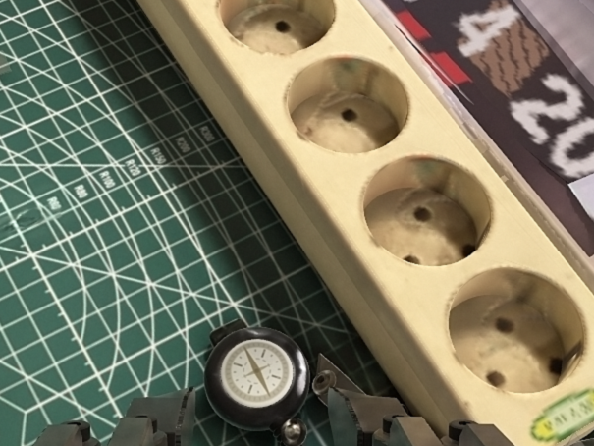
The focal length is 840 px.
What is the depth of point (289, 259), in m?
0.289
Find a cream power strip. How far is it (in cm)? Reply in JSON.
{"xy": [245, 38], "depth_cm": 29.7}
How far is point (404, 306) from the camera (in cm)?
23.7
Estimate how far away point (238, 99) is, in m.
0.277
